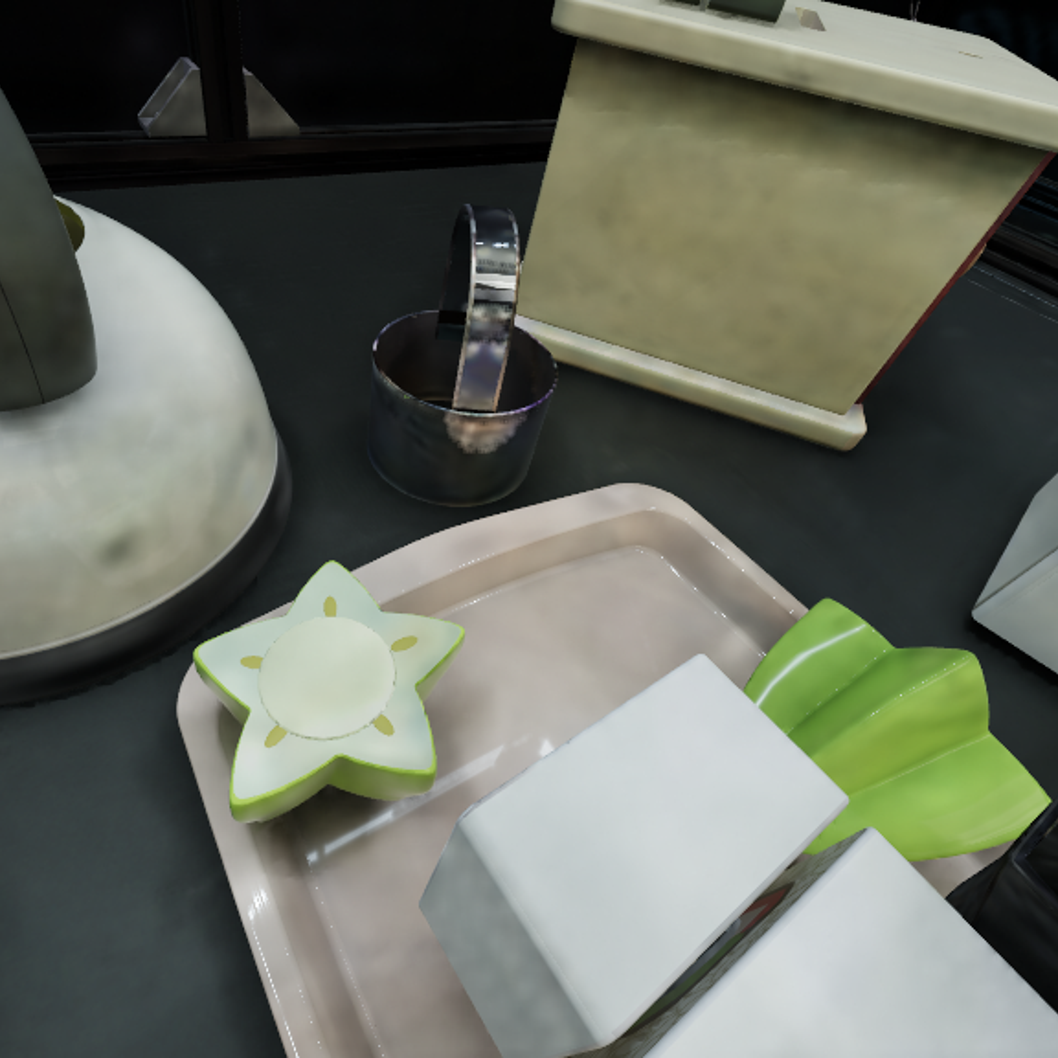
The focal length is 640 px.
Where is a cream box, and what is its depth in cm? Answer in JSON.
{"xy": [809, 191], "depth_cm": 19.5}
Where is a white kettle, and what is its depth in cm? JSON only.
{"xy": [0, 509], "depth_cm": 11.2}
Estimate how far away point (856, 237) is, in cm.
19.8
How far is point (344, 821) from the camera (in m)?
0.126
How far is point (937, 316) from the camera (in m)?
0.340
